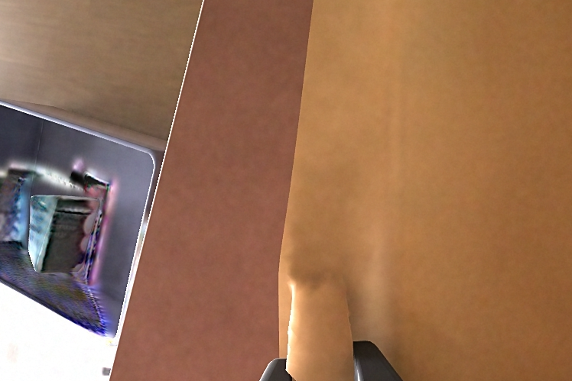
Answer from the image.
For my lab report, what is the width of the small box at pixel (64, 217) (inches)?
About 5.1 in
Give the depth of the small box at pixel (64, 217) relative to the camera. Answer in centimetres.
About 155.6 cm
